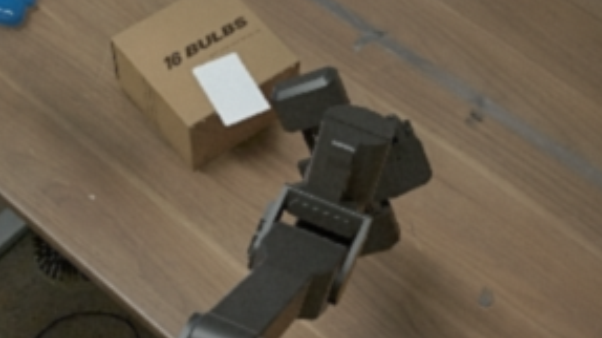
**What does the white card @ (233, 89) measure across? I need it in mm.**
roughly 54 mm

**Could you estimate how far the cardboard box @ (158, 85) is from the camera? I need it in mm.**
roughly 1117 mm

**Please report the distance between the lens and the white card @ (233, 89). I need it in mm.**
roughly 1113 mm

